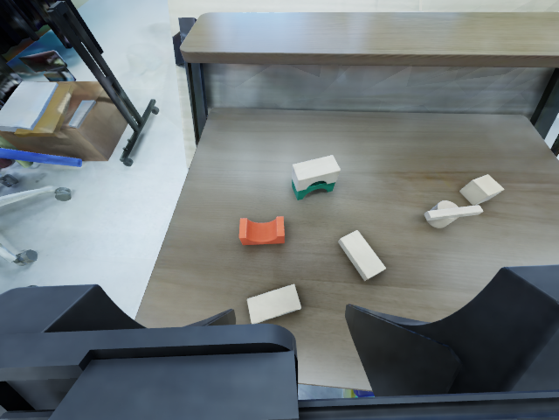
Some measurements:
distance from the wood rectangular block at (355, 249) to the surface at (225, 242)?
a: 178 mm
b: 304 mm
c: 517 mm
a
Range to the wood rectangular block at (355, 249)?
a: 29 mm
b: 62 mm
c: 133 mm
d: 286 mm
d
Can you tell me whether the surface at (555, 96) or the wood bar block at (465, 213) is closer to the camera?
a: the surface at (555, 96)
b: the wood bar block at (465, 213)
b
